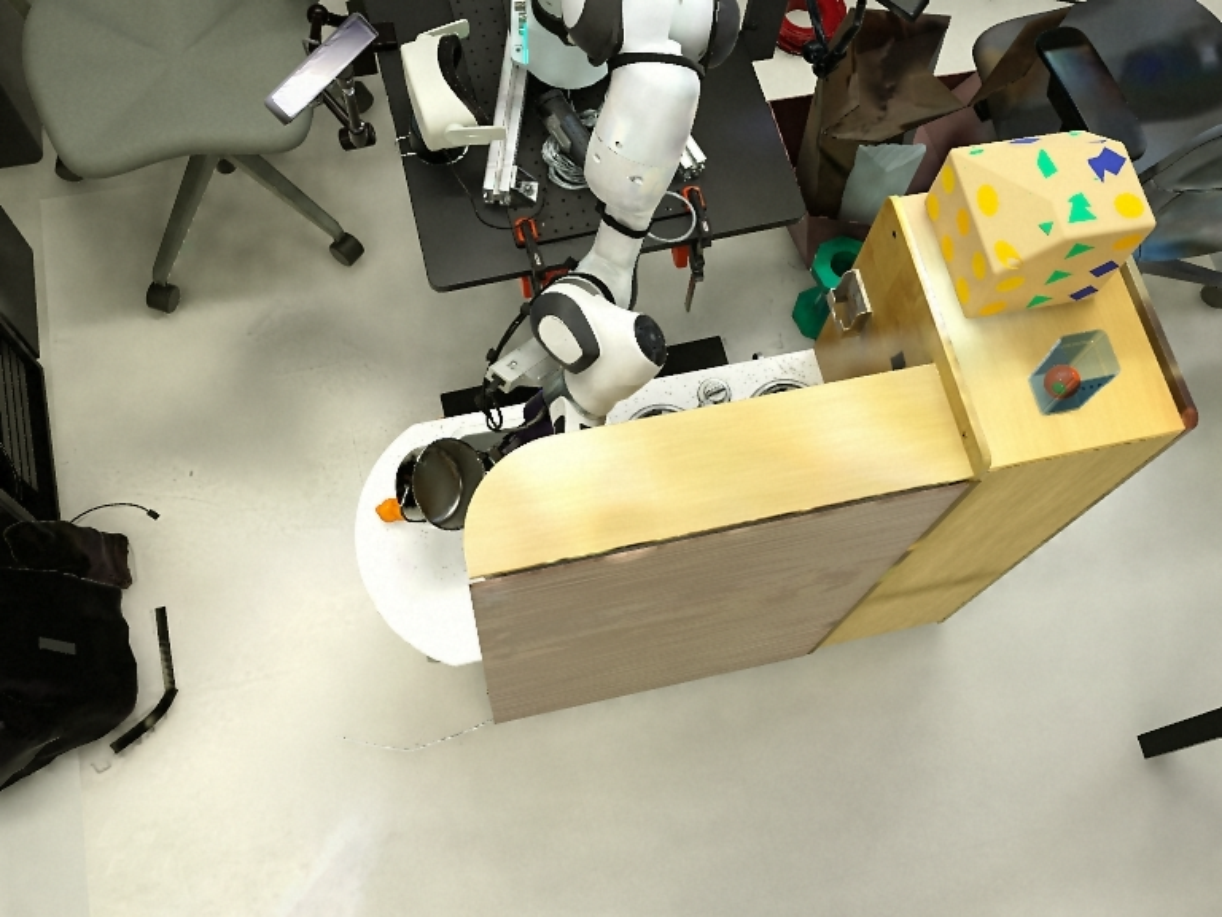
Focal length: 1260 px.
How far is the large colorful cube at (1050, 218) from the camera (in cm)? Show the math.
Physical span ≈ 25.3 cm
Edges: (935, 238), (1146, 202)
Span in pixels = √((1146 − 935)² + (238 − 202)²) = 214 px
Depth = focal length × physical span / span in pixels = 1260 × 25.3 / 214 = 149.0 cm
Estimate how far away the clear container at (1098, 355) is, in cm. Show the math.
Physical span ≈ 11.8 cm
Edges: (1035, 403), (1108, 339)
Span in pixels = √((1108 − 1035)² + (403 − 339)²) = 97 px
Depth = focal length × physical span / span in pixels = 1260 × 11.8 / 97 = 153.3 cm
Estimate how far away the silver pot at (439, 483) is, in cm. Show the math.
Physical span ≈ 13.4 cm
Edges: (419, 525), (455, 437)
Span in pixels = √((455 − 419)² + (525 − 437)²) = 95 px
Depth = focal length × physical span / span in pixels = 1260 × 13.4 / 95 = 177.7 cm
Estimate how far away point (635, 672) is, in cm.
219.3
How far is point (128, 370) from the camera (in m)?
2.569
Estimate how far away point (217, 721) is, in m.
2.330
